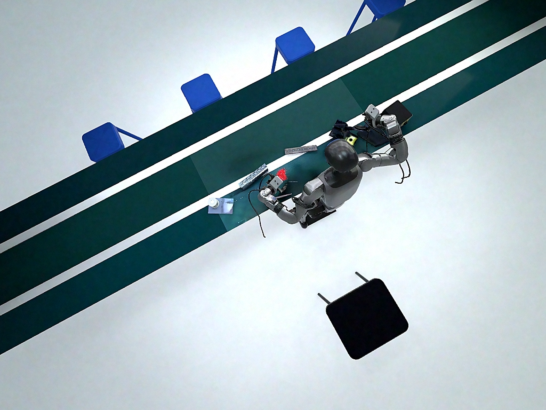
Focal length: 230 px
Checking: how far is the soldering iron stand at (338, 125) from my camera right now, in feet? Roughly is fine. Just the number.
5

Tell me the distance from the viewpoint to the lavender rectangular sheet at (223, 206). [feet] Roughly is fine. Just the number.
5

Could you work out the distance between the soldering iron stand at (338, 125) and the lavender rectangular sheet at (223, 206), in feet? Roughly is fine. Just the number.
3

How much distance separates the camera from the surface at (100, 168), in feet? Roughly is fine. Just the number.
5

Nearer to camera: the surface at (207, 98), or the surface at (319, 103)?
surface at (319, 103)

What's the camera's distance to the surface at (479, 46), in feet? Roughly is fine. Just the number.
5

